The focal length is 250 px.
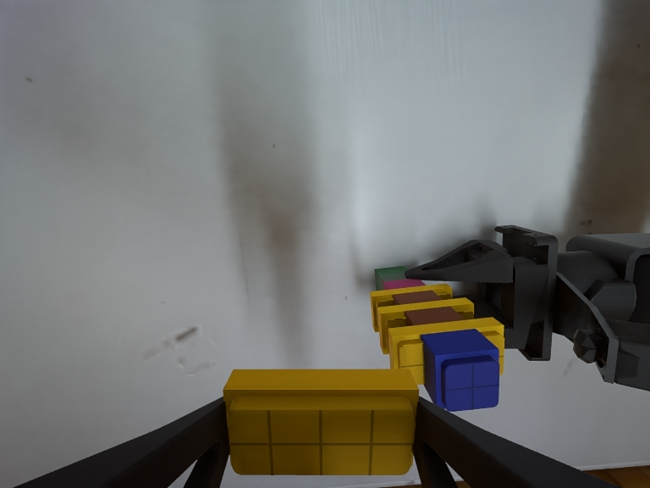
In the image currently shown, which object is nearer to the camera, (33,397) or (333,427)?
(333,427)

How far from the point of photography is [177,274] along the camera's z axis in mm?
263

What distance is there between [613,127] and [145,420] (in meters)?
0.588

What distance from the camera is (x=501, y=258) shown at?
186 millimetres

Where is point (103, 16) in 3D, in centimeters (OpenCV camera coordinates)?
(-19.2, -19.7, 21.7)

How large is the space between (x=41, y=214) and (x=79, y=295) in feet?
0.289

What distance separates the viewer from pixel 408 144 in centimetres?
24.1

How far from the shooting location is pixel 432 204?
252 mm

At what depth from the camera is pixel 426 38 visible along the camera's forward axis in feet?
0.735

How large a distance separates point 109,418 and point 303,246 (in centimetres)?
31.0

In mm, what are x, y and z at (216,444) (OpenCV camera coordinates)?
(-34, 62, 78)

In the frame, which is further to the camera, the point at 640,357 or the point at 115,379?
the point at 115,379

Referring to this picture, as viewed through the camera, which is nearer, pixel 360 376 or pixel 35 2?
pixel 360 376

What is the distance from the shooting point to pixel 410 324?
0.159 meters

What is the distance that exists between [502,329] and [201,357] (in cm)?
28.8

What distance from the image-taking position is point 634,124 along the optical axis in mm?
240

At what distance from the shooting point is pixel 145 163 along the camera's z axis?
0.791ft
